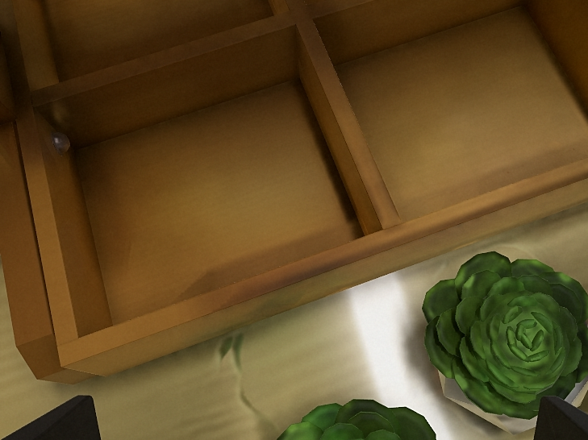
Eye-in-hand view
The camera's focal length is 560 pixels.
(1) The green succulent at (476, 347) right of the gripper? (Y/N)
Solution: Y
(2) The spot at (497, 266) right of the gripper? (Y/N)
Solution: Y
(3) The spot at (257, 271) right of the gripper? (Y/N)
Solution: N
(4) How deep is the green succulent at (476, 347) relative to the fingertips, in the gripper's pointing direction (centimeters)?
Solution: 8.1 centimeters
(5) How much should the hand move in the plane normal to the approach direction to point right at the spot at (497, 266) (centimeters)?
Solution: right 7.2 centimeters and down 2.4 centimeters
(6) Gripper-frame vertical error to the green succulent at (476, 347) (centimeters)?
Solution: down 4.1 centimeters
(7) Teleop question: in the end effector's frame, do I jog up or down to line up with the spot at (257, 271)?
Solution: down
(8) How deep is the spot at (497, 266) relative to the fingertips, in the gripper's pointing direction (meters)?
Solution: 0.111 meters
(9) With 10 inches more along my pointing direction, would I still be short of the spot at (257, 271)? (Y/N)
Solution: N
